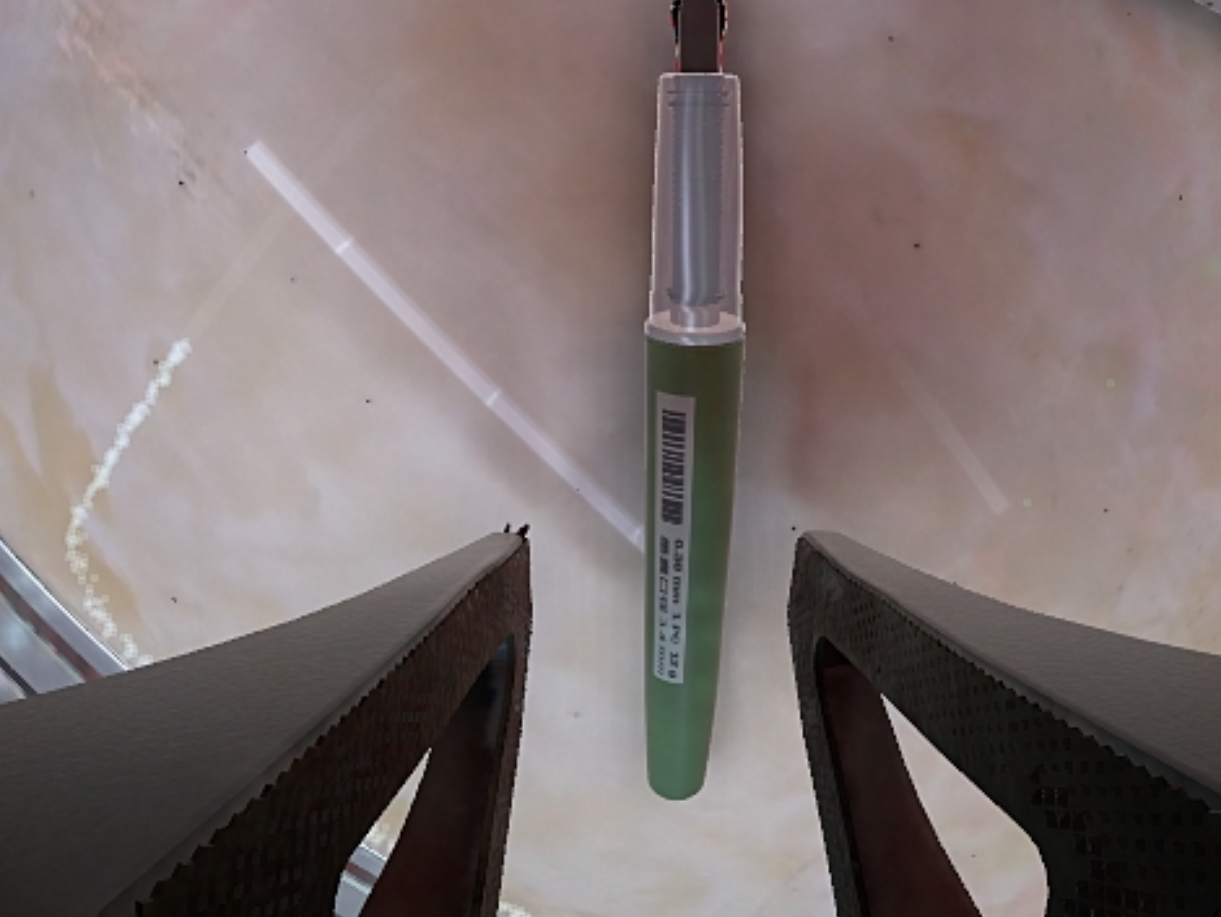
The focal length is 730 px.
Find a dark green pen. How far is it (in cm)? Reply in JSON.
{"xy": [684, 622], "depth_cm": 9.3}
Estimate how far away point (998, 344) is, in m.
0.09
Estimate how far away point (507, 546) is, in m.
0.07
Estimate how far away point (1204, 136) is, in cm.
8.2
